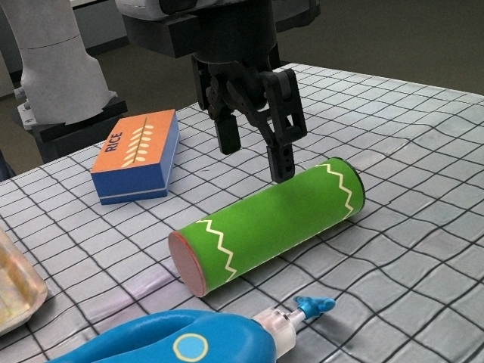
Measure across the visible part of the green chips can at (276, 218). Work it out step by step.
True span ~ 6.5 cm
Edge pixels: (263, 190), (291, 248)
Span in pixels = sqrt((291 - 263)**2 + (248 - 190)**2) = 64 px
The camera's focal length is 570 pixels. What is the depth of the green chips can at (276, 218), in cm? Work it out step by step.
Depth = focal length * true span / span in pixels = 570 * 6.5 / 64 = 57.9 cm
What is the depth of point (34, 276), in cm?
60.1
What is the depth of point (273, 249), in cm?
55.7
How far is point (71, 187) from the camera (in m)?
0.824
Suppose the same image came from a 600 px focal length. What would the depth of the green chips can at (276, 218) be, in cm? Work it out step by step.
Depth = focal length * true span / span in pixels = 600 * 6.5 / 64 = 60.9 cm
